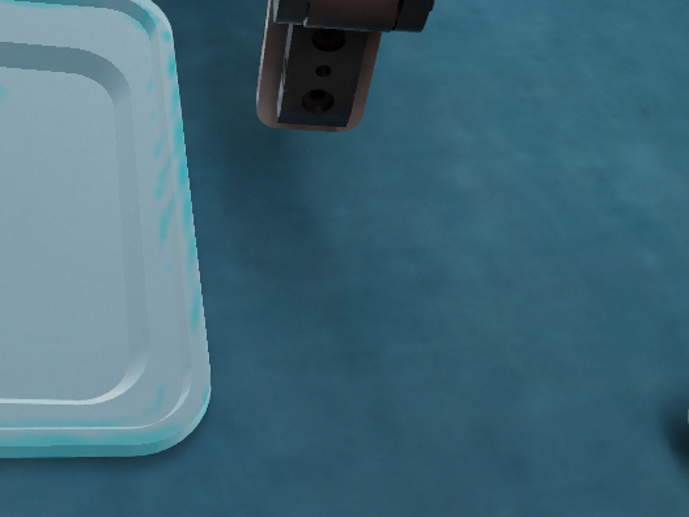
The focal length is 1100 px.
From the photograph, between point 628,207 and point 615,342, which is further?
point 628,207

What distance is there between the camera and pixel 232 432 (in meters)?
0.254

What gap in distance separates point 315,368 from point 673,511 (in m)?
0.094

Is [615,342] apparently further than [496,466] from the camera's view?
Yes

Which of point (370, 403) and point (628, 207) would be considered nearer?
point (370, 403)

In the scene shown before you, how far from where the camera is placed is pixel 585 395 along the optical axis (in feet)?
0.949

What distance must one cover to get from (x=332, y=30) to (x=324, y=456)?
102 mm

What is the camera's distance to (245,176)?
0.983 feet

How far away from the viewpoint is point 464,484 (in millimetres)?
264

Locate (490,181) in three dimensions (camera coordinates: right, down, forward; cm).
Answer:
(4.2, -2.2, 32.4)

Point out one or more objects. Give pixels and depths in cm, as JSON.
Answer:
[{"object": "translucent blue plastic lid", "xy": [5, 170], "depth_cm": 27.5}]

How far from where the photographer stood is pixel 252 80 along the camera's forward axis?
321 millimetres

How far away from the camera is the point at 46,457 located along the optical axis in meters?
0.238

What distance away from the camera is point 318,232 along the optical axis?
0.296m

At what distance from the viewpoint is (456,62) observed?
350 millimetres

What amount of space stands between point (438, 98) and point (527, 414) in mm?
106

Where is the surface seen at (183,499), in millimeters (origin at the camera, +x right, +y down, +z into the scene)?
(-36, 53, 242)

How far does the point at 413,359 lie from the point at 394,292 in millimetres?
20
